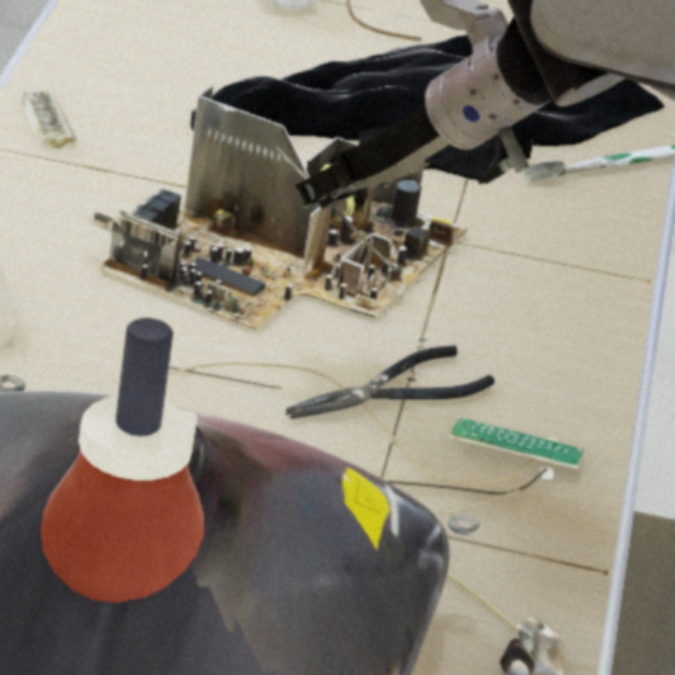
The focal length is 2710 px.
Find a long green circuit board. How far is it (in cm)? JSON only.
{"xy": [540, 451], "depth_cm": 197.0}
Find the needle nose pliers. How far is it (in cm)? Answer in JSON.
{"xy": [354, 395], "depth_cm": 201.1}
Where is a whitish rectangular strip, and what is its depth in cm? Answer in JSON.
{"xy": [51, 118], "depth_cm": 232.6}
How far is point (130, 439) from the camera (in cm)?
159.4
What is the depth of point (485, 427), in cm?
199.5
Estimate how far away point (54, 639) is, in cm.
160.4
